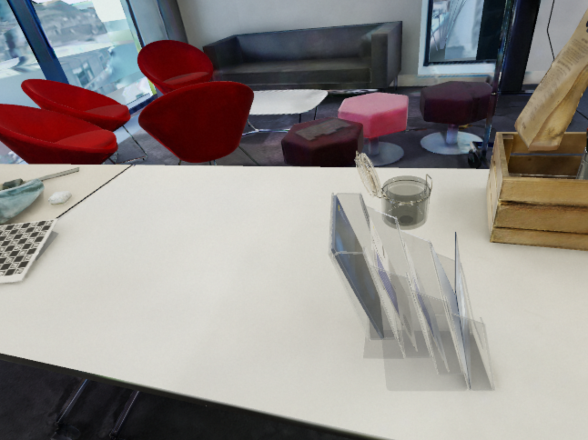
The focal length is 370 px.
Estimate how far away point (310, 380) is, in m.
0.537
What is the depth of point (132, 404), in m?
1.219
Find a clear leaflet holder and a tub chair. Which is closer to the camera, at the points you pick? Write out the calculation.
Clear leaflet holder: pixel (423, 355), depth: about 45.1 cm
Tub chair: pixel (176, 124), depth: about 209.6 cm
Comparison: 45.1 < 209.6
Closer: clear leaflet holder
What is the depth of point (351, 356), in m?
0.560
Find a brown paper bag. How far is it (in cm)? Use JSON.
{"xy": [550, 96], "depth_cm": 60.5}
